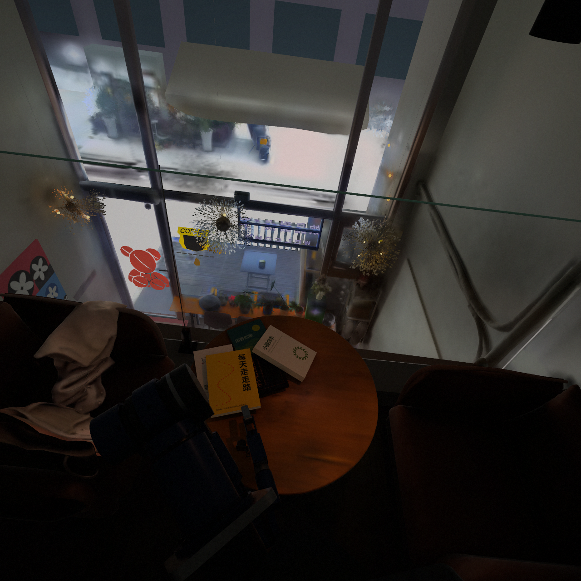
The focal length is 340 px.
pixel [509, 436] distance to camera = 4.9ft
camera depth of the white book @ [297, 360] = 4.2ft
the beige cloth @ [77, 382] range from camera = 4.7ft
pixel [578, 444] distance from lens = 4.1ft
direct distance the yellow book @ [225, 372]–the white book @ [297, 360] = 0.9ft
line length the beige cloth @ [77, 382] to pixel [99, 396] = 0.3ft
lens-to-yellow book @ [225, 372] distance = 3.9ft
